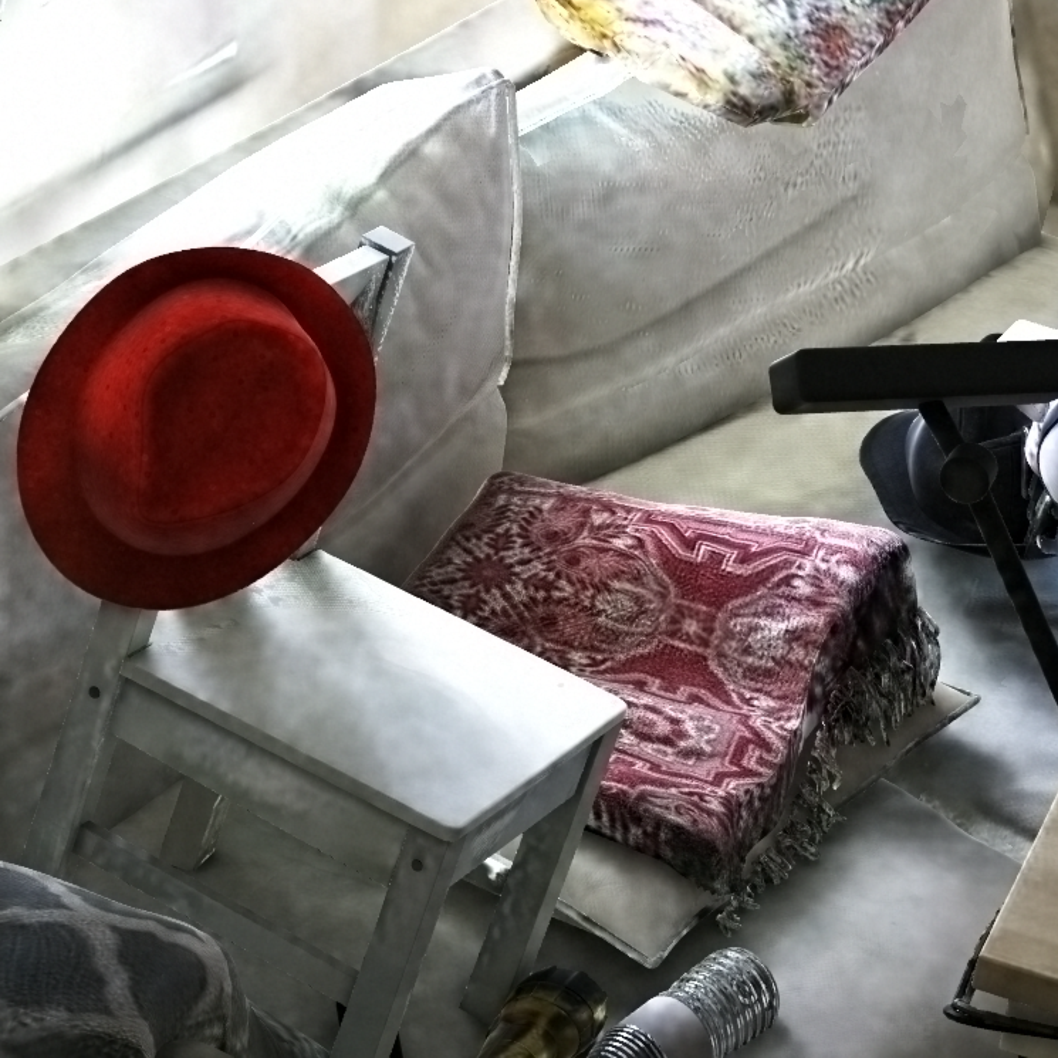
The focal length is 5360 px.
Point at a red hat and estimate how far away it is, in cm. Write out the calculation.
Position in the image: (142, 431)
Opposite edges: (54, 565), (332, 287)
Span in pixels = √((332 − 54)² + (565 − 287)²) = 393 px
True span ≈ 26.2 cm
Distance = focal length × true span / span in pixels = 5360 × 26.2 / 393 = 357.3 cm
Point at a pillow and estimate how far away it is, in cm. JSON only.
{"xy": [614, 881], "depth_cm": 387.4}
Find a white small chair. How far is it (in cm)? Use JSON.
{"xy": [334, 696], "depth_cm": 363.8}
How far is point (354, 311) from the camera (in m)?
3.698
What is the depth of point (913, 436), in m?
4.395
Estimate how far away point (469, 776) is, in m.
3.593
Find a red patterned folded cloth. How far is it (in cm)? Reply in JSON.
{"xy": [703, 656], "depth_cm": 407.8}
